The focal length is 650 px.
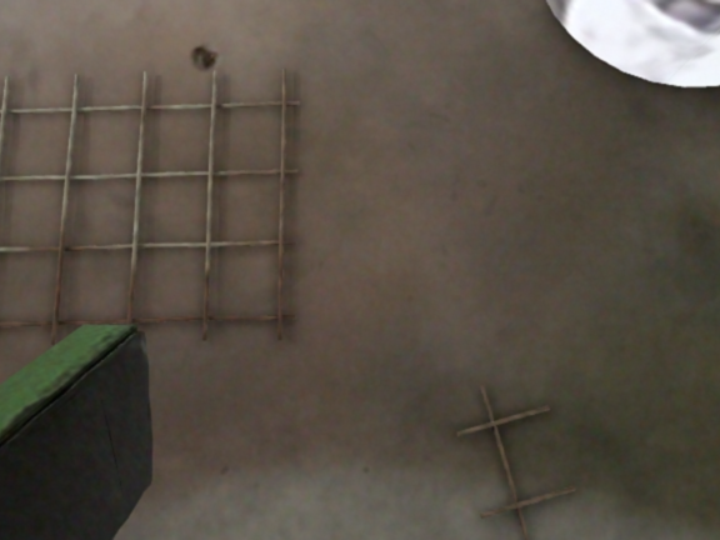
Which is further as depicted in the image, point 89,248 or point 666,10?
point 89,248

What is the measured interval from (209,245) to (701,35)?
1.224 feet

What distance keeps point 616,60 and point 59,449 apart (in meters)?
0.52

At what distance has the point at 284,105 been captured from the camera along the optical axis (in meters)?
0.51

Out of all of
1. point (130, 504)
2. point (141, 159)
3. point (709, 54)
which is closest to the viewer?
point (130, 504)

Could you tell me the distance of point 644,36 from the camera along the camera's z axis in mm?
445

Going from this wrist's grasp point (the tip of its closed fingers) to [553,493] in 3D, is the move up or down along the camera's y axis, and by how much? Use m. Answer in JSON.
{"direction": "down", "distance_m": 0.138}

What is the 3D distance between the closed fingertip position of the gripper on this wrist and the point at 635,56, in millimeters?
456

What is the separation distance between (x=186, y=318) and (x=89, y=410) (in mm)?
421

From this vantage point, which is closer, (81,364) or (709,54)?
(81,364)

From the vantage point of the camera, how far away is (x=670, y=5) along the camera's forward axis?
0.40 m

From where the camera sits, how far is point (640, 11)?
42.3cm

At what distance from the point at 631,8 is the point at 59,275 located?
44.8cm

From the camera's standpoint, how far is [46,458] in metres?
0.06

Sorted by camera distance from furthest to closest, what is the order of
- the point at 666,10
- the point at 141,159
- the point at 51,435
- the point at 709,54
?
the point at 141,159, the point at 709,54, the point at 666,10, the point at 51,435

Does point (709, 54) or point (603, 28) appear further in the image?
point (603, 28)

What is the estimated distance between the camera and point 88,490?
0.234 ft

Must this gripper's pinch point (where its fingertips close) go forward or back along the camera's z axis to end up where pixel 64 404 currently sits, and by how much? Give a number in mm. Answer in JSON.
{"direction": "back", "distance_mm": 34}

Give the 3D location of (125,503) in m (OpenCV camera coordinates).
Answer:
(-0.029, 0.029, 0.082)

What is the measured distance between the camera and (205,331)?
474 mm

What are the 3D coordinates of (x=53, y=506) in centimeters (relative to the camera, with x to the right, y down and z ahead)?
(-2.9, 2.3, 6.4)

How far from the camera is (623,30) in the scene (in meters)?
0.45

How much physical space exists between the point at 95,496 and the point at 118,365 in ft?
0.05

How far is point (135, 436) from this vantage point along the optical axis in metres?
0.08

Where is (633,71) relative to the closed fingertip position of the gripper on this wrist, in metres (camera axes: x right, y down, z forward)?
(0.198, -0.170, 0.397)

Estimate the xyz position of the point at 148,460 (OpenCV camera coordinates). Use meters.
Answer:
(-0.028, 0.026, 0.088)
